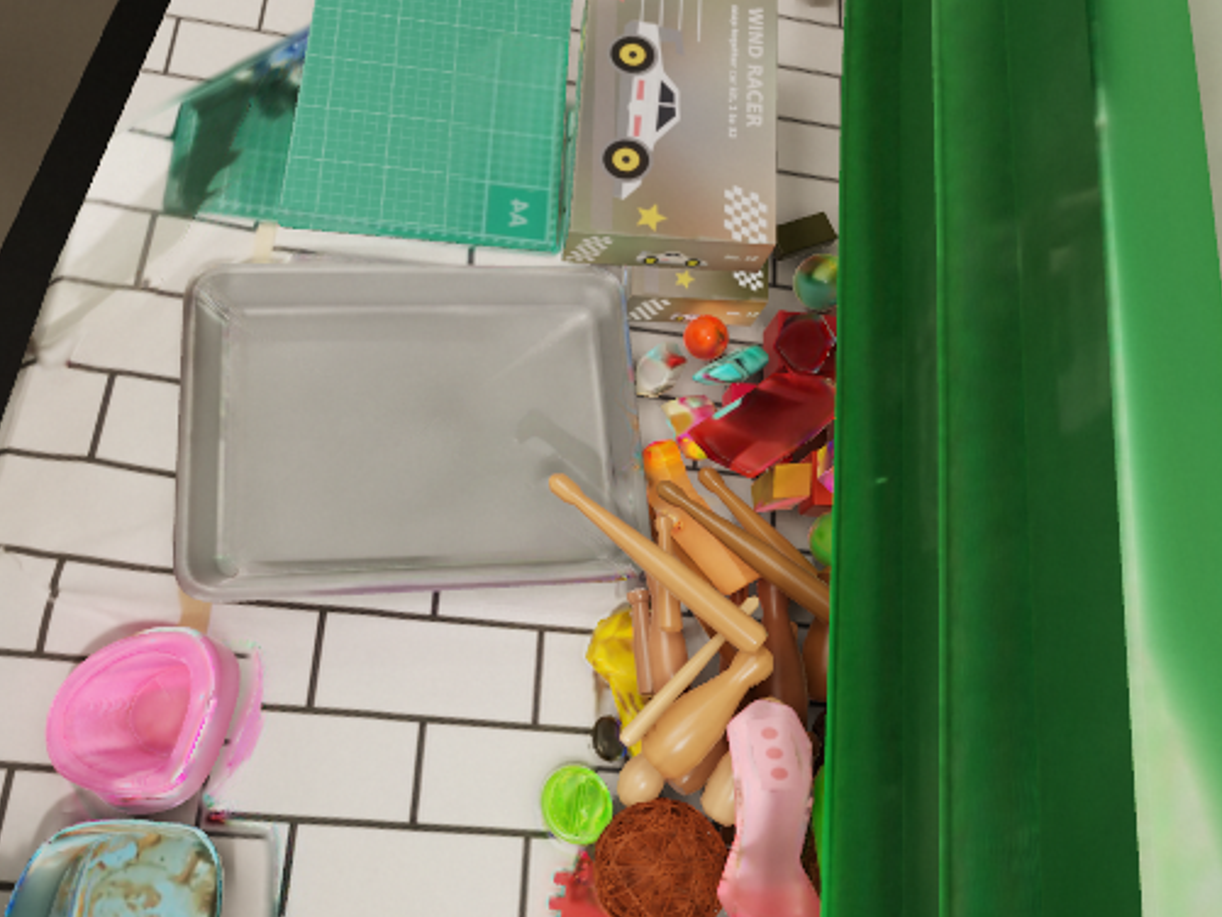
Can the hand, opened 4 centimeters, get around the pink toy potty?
No.

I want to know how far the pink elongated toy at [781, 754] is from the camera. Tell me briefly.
That's 62 centimeters.

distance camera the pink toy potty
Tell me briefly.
It's about 63 centimeters away.

